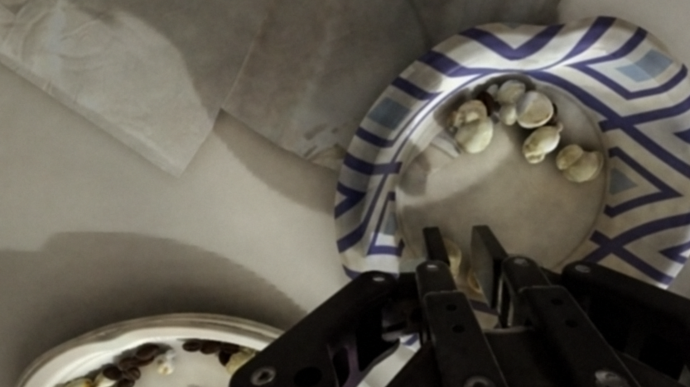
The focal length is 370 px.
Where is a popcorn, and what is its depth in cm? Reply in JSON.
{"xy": [469, 122], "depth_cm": 15.0}
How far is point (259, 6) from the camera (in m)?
0.141
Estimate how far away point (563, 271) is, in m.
0.120
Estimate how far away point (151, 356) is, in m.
0.202
